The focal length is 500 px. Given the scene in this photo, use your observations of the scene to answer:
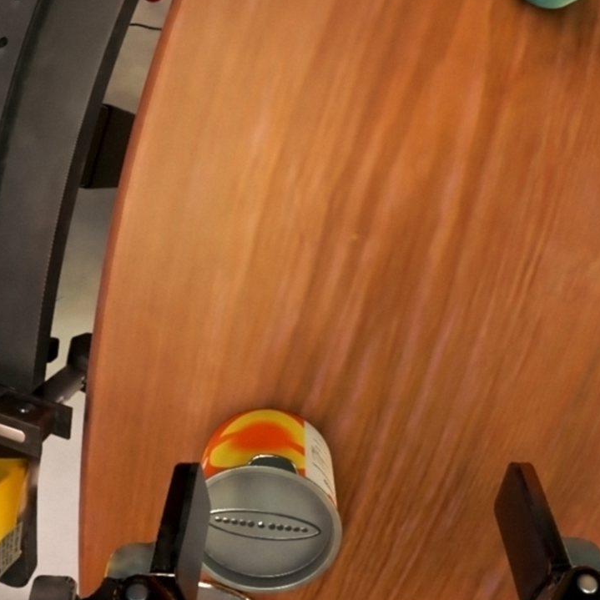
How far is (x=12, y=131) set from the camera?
8.36 inches

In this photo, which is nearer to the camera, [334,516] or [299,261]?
[334,516]

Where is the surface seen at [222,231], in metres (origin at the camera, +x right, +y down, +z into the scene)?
(-0.034, -0.030, 0.217)

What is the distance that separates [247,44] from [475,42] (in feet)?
0.326

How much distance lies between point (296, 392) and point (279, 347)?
23mm

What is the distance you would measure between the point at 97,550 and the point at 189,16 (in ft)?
0.929

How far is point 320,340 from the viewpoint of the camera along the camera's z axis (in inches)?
8.90

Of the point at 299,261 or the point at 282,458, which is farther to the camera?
the point at 299,261

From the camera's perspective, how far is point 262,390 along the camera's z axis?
0.231 metres

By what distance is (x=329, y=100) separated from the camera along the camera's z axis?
206mm

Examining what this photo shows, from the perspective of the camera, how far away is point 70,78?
209 mm

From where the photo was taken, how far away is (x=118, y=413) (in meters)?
0.233

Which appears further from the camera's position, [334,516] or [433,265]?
[433,265]

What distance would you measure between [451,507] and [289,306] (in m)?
0.139

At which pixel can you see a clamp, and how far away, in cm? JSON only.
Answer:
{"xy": [18, 419], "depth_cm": 19.4}

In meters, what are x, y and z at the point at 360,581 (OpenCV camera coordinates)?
(0.034, 0.159, 0.253)

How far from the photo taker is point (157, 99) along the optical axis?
0.674 ft

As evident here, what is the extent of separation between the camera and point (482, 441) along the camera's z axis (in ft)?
0.774
